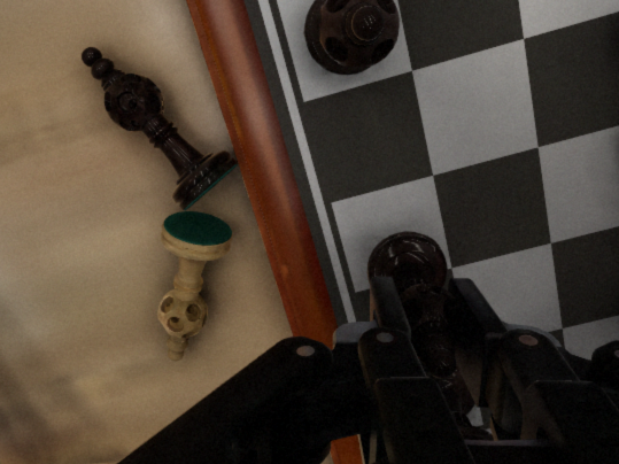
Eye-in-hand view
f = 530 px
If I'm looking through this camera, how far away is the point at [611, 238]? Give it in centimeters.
About 21.2 centimeters
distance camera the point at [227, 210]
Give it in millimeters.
About 226 millimeters
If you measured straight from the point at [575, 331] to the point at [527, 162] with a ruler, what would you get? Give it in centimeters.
About 7.8 centimeters
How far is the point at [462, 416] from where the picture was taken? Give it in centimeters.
About 20.6 centimeters
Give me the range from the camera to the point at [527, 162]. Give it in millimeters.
About 201 millimeters
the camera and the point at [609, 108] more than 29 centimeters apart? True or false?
False
